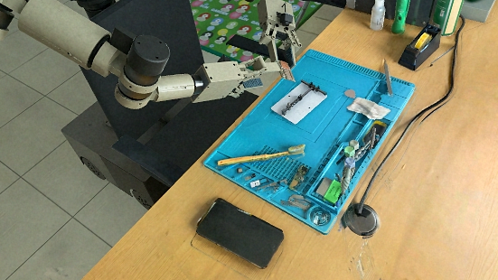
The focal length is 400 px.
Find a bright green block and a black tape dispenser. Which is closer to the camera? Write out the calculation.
Bright green block: pixel (332, 190), depth ≈ 78.4 cm
Black tape dispenser: pixel (411, 52), depth ≈ 100.0 cm
Depths: 78.4 < 100.0
Closer: bright green block
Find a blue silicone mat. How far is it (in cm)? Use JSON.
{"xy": [335, 117], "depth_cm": 92.9}
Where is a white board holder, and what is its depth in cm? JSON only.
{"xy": [292, 103], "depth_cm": 95.1}
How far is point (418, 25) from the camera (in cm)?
113.2
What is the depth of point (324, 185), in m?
0.794
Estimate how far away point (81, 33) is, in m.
0.599
